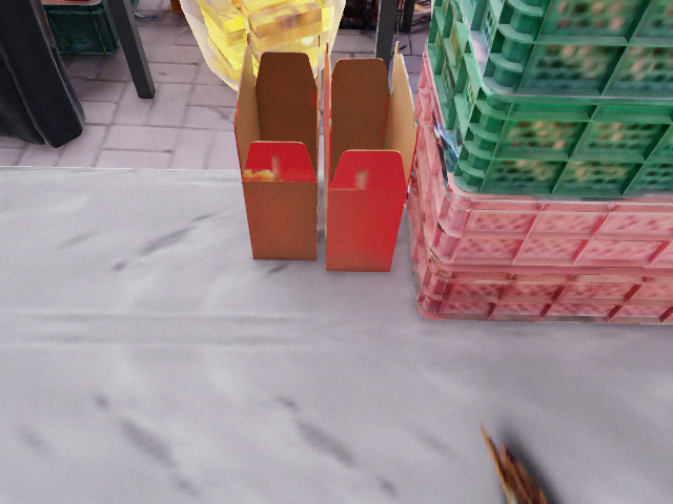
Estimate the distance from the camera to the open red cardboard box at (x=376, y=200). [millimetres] 960
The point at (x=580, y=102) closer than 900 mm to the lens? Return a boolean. True
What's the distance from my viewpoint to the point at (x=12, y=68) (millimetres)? 1232
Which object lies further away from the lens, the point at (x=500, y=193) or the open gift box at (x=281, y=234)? open gift box at (x=281, y=234)
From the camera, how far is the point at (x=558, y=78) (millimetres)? 641
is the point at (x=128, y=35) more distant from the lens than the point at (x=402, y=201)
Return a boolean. True
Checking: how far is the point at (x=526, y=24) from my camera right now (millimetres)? 587
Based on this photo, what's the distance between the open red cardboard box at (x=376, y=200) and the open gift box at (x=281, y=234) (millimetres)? 232
